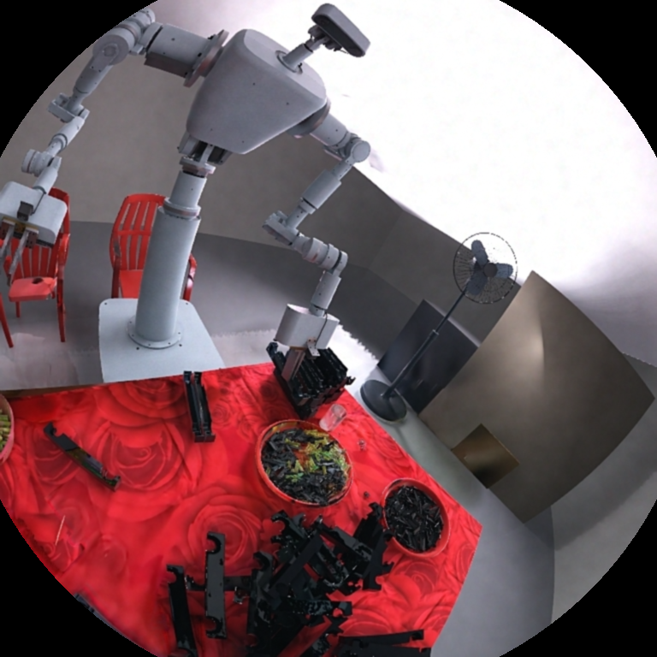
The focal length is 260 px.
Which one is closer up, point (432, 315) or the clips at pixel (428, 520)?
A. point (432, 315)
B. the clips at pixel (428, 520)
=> B.
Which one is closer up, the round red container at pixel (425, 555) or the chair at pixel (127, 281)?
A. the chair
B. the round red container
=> B.
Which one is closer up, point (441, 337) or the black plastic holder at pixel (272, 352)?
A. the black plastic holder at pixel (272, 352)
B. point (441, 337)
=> A.
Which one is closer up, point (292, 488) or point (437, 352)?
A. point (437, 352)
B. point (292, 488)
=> B.
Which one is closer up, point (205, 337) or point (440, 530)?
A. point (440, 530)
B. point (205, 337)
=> A.
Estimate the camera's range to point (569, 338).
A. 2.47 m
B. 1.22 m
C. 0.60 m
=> B.
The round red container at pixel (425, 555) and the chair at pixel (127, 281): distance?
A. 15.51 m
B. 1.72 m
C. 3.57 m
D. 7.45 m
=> B.
